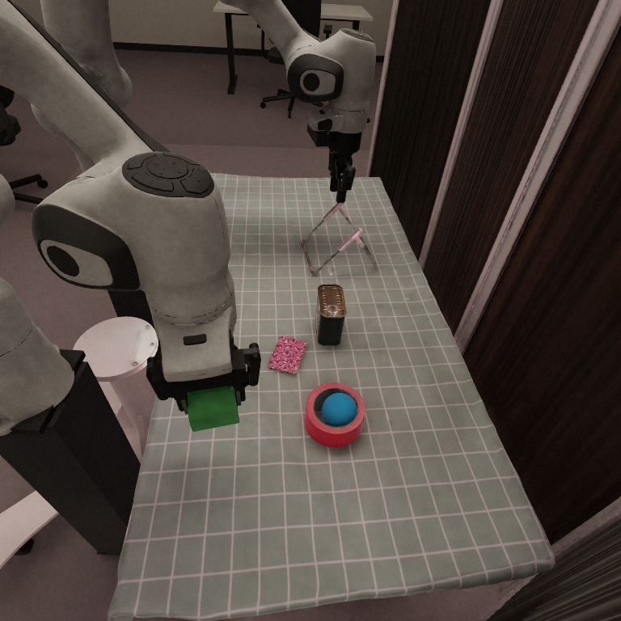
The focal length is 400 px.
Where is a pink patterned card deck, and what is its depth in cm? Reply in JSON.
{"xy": [287, 346], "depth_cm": 82.5}
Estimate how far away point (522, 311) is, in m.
0.894
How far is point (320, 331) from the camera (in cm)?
81.6
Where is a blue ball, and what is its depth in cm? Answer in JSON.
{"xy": [337, 414], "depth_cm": 66.5}
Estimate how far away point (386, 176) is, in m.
1.656
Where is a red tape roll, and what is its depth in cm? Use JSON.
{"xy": [320, 394], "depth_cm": 70.6}
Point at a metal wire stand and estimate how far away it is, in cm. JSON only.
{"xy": [361, 243], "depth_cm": 96.0}
